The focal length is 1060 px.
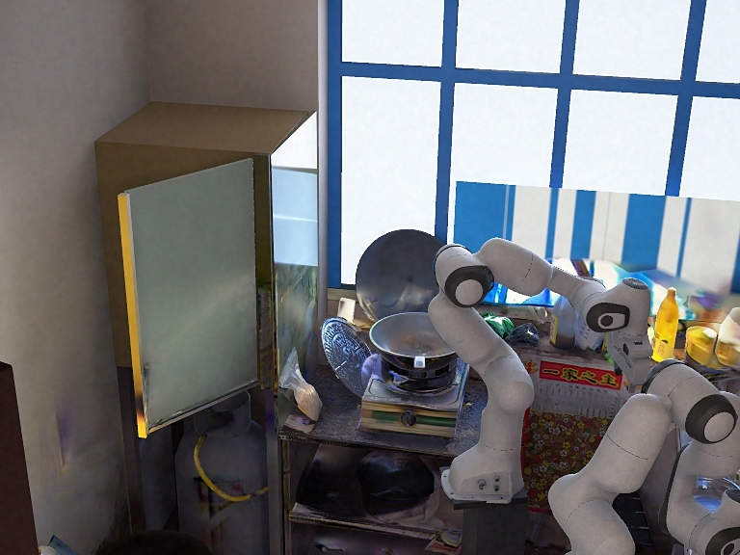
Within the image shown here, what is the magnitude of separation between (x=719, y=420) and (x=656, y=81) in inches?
54.10

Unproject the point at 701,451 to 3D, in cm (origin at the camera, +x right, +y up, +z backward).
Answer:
(69.0, -36.2, -220.5)

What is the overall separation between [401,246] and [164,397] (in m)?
0.998

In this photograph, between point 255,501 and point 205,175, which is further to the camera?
point 255,501

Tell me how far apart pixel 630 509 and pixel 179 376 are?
1.498m

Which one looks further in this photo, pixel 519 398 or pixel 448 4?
pixel 448 4

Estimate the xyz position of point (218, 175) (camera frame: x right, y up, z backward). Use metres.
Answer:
(-0.392, 0.263, -2.742)

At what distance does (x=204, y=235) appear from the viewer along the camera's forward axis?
2774mm

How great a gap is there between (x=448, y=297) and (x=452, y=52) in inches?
37.94

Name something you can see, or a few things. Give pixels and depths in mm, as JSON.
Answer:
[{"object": "round metal disc", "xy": [352, 362], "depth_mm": 3373}, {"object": "yellow jar", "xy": [703, 351], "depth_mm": 3290}, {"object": "yellow bottle", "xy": [667, 311], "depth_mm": 3264}]

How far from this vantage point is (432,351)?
331.6cm

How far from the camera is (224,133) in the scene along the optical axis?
2979 mm

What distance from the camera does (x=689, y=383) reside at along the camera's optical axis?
83.23 inches

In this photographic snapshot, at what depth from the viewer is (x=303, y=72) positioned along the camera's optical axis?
3.164m

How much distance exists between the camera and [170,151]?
286.7 cm

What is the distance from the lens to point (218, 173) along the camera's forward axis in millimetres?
2740

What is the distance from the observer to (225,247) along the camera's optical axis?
2.836m
